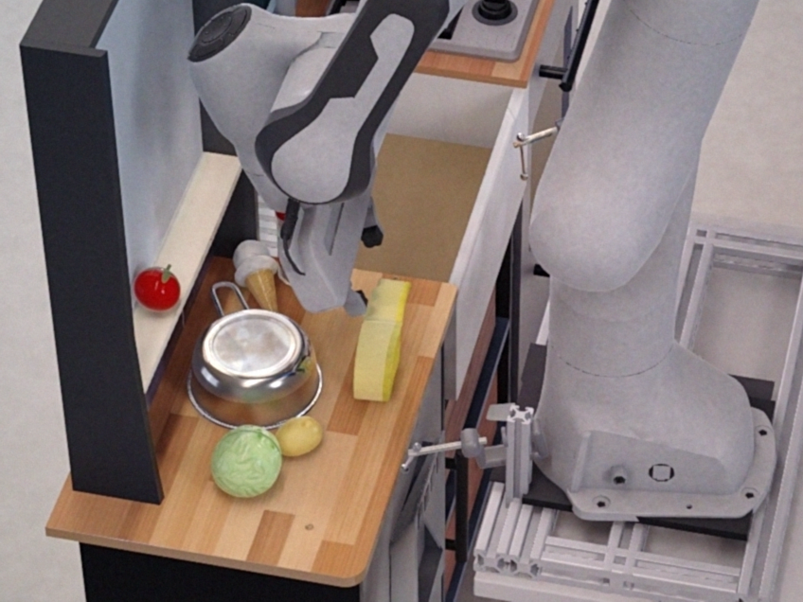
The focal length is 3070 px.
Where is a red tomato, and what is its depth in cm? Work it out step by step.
Pixel: (161, 290)
Endpoints: (146, 268), (167, 310)
Size in pixels = √((167 - 146)² + (310 - 268)²) = 47 px
Actual size ≈ 4.2 cm
Distance from the camera = focal length × actual size / size in pixels = 3070 × 4.2 / 47 = 274.3 cm
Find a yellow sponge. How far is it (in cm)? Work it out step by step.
Pixel: (386, 332)
Endpoints: (371, 400), (389, 279)
Size in pixels = √((389 - 371)² + (400 - 279)²) = 122 px
Actual size ≈ 11.8 cm
Distance from the camera = focal length × actual size / size in pixels = 3070 × 11.8 / 122 = 296.9 cm
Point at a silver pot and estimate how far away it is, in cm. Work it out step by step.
Pixel: (228, 369)
Endpoints: (195, 346), (322, 381)
Size in pixels = √((322 - 195)² + (381 - 346)²) = 132 px
Actual size ≈ 12.6 cm
Distance from the camera = focal length × actual size / size in pixels = 3070 × 12.6 / 132 = 293.0 cm
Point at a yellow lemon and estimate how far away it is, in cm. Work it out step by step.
Pixel: (293, 439)
Endpoints: (292, 418), (306, 452)
Size in pixels = √((306 - 292)² + (452 - 418)²) = 37 px
Actual size ≈ 3.3 cm
Distance from the camera = focal length × actual size / size in pixels = 3070 × 3.3 / 37 = 273.8 cm
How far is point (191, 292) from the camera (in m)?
2.937
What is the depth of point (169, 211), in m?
2.826
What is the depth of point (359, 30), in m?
2.436
